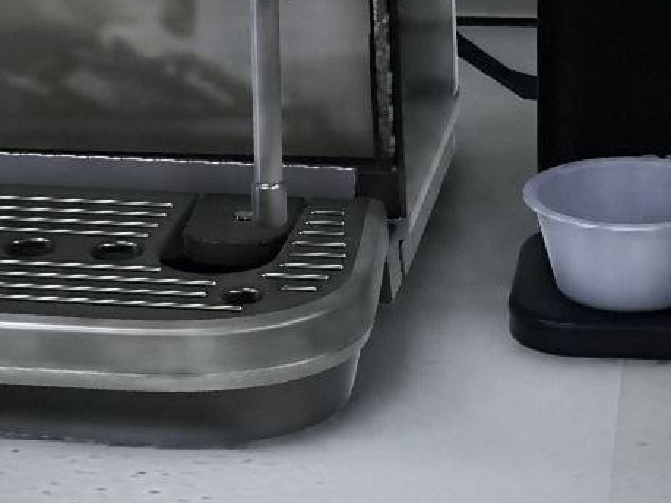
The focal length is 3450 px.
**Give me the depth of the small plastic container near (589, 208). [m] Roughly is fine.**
1.3 m

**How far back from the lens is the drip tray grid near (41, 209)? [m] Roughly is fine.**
1.3 m

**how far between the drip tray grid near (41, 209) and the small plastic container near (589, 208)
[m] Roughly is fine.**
0.2 m

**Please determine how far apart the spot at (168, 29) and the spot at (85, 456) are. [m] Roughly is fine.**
0.2 m

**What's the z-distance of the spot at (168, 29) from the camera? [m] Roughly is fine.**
1.3 m

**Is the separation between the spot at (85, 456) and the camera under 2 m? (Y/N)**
Y

